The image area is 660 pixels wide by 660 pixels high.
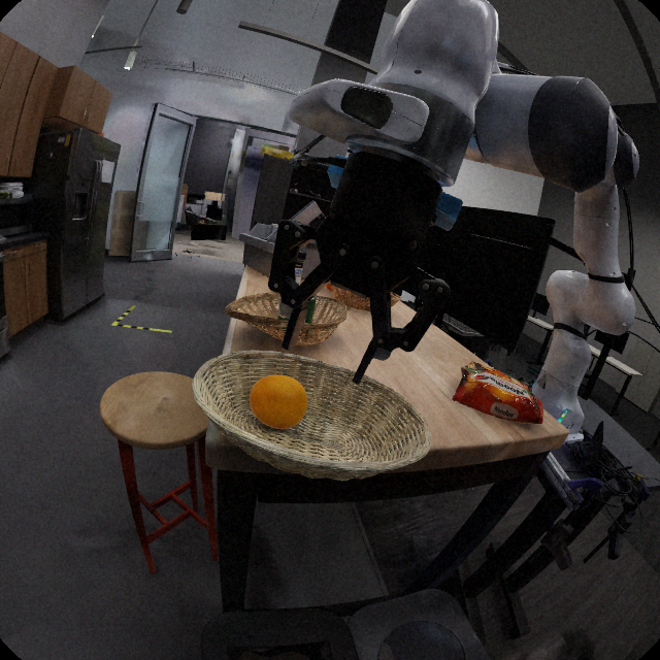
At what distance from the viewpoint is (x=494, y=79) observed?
0.581 feet

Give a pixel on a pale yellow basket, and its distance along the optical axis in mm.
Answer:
(384, 416), 331 mm

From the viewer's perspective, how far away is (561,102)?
0.438ft

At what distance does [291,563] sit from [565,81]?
57.26 inches

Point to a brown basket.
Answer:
[265, 322]

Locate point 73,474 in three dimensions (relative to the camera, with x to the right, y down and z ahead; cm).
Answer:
(-120.3, 68.0, 99.8)

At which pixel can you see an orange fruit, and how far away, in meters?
(286,395), 0.282 meters

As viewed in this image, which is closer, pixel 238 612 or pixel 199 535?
pixel 238 612

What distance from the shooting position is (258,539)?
1072 mm

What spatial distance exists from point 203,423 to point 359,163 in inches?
27.87

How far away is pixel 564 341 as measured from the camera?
1.840ft

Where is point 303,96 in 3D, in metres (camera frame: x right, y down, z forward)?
(-0.016, -0.142, 0.152)

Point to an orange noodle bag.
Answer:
(525, 405)

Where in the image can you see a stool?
(164, 417)

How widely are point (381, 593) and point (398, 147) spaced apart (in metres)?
1.394

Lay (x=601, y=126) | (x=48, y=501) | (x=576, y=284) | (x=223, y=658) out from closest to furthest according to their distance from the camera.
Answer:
(x=601, y=126) < (x=223, y=658) < (x=576, y=284) < (x=48, y=501)

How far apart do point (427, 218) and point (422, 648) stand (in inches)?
38.83

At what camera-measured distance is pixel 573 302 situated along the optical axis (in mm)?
543

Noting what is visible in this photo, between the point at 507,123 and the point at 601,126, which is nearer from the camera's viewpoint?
the point at 601,126

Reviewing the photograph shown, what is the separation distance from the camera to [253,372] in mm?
340

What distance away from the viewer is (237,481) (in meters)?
0.308

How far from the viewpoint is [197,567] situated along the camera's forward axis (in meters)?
0.860
